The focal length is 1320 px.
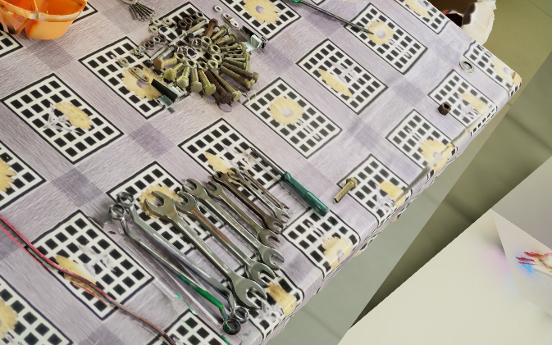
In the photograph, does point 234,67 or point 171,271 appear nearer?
point 171,271

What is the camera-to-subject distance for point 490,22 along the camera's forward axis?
8.346ft

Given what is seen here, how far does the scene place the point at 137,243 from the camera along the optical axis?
66.04 inches

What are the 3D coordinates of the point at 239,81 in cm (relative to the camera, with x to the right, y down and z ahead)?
(-5.7, -14.0, 202.0)

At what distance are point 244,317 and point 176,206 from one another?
186mm

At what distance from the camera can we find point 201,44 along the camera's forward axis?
203.7 cm

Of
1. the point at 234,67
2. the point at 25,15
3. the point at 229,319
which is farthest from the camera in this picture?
the point at 234,67

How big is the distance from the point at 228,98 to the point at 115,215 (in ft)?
1.205

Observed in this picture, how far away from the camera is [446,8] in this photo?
2.623 meters

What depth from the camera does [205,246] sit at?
173.4 centimetres

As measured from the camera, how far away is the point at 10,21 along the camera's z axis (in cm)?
182.9

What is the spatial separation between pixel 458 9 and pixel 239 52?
69.3cm

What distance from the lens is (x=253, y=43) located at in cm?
210.3

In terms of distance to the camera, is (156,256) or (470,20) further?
(470,20)

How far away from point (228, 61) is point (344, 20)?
313mm

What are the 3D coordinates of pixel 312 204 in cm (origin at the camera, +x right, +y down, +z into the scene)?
(5.2, 4.6, 189.8)

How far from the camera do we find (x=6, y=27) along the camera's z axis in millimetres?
1837
